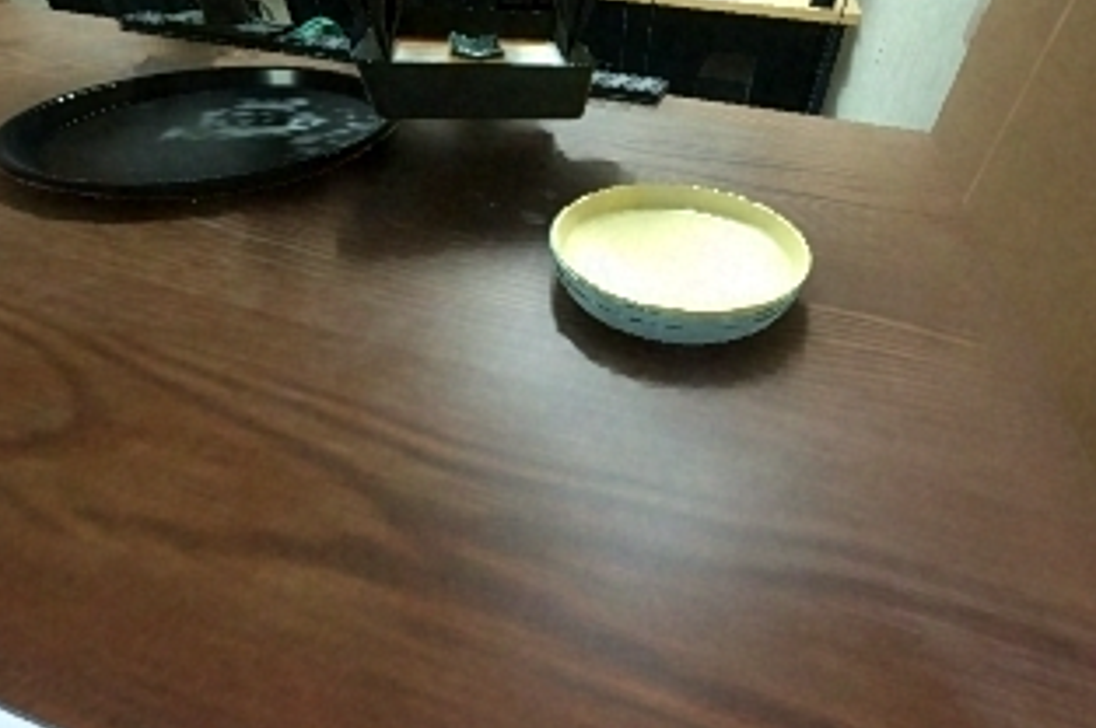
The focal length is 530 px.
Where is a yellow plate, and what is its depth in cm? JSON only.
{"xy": [719, 239], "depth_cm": 42.5}
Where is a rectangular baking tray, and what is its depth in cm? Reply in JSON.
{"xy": [540, 78], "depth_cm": 41.6}
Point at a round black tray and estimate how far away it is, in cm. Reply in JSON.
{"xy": [295, 138], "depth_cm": 56.7}
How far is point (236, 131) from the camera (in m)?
0.57
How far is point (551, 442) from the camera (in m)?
0.28
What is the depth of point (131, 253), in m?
0.40
